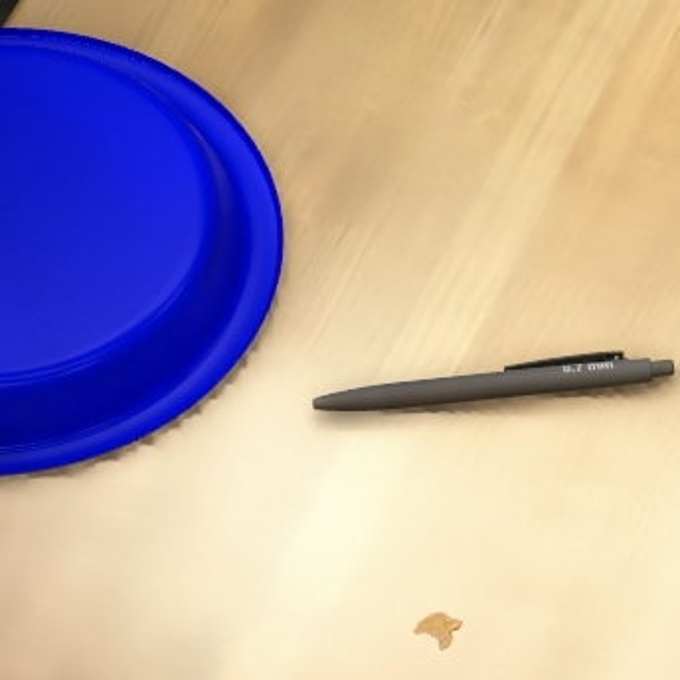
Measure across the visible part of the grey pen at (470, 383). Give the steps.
Real size ≈ 13.7 cm
Opposite edges: (312, 400), (673, 362)
Size in pixels = √((673 - 312)² + (400 - 362)²) = 363 px
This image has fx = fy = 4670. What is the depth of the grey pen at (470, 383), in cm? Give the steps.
Distance = focal length · real size / size in pixels = 4670 · 13.7 / 363 = 176.3 cm
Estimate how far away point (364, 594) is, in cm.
171.0
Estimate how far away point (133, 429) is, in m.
1.75
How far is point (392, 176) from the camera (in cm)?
183.4
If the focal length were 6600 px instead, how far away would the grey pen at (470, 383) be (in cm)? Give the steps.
Distance = focal length · real size / size in pixels = 6600 · 13.7 / 363 = 249.1 cm
